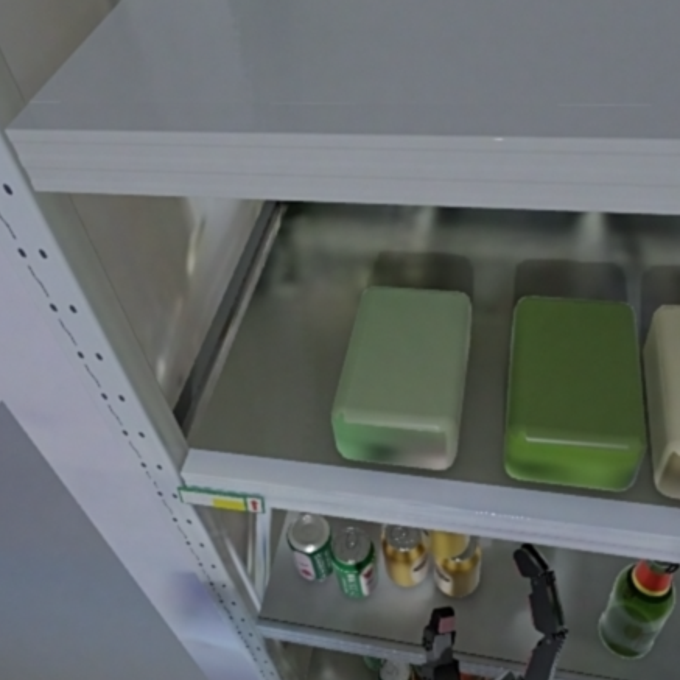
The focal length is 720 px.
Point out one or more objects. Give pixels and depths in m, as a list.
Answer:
- green bottle [623, 615]: 0.910 m
- short green can [352, 548]: 1.020 m

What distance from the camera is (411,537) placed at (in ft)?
3.363

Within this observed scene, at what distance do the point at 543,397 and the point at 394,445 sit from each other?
0.491 ft

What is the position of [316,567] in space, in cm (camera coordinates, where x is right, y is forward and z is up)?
(-3.4, 106.1, -33.3)

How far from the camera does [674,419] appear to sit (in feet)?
2.162

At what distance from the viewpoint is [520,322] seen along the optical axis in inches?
29.84

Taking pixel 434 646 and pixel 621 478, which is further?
pixel 434 646

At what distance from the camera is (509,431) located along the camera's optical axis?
0.676 m

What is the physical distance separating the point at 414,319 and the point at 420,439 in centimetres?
14.1

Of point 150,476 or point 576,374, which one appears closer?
point 576,374

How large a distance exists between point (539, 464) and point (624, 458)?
0.249 feet

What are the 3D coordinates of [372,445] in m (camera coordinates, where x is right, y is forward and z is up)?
(0.033, 0.719, -0.105)

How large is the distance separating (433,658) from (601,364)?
1.411ft

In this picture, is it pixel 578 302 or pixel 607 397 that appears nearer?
pixel 607 397

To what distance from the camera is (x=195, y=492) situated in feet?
2.572

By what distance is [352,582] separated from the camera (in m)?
1.040

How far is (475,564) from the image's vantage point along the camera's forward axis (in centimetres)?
100.5

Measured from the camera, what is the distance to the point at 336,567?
1023mm
